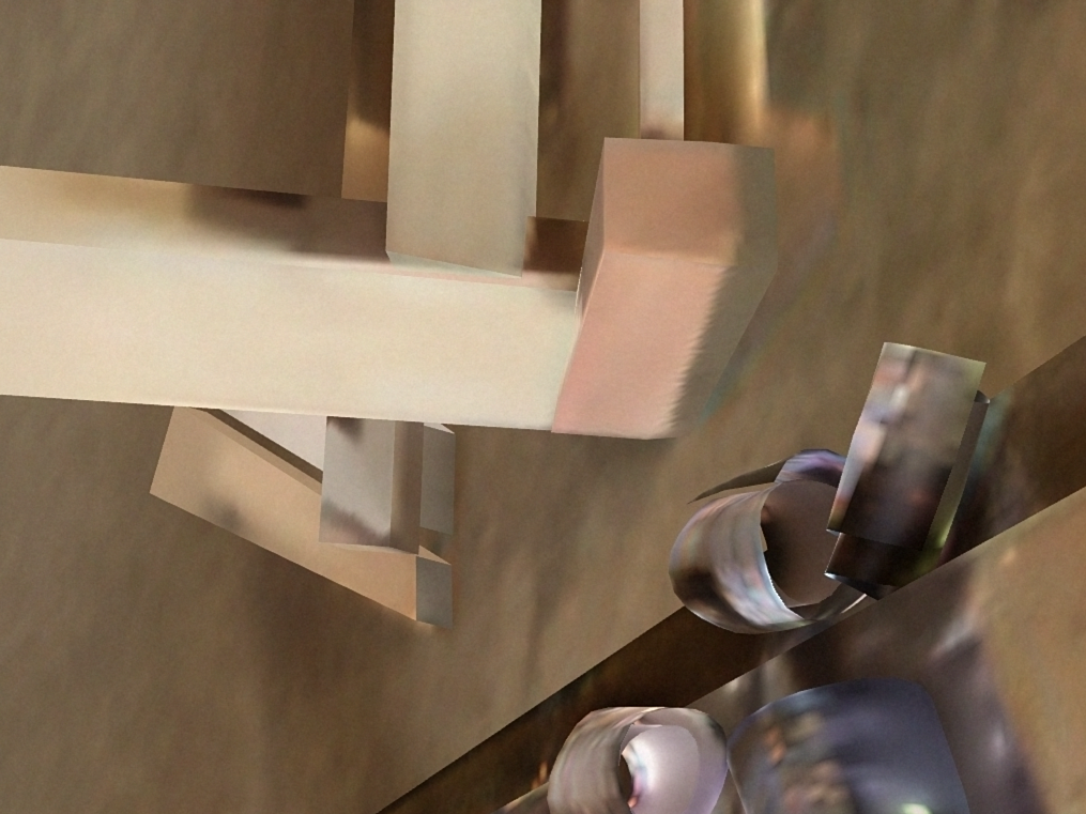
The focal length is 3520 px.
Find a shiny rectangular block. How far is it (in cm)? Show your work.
Position in the image: (906, 415)
Opposite edges: (847, 456), (962, 490)
Size in the image = √((962 − 847)² + (490 − 456)²) = 120 px
Real size ≈ 1.5 cm
Distance = focal length × real size ÷ size in the image = 3520 × 1.5 ÷ 120 = 44.0 cm
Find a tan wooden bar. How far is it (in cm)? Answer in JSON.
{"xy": [421, 583], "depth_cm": 209.0}
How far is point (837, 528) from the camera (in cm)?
43.3
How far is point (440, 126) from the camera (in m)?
1.77
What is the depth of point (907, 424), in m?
0.43
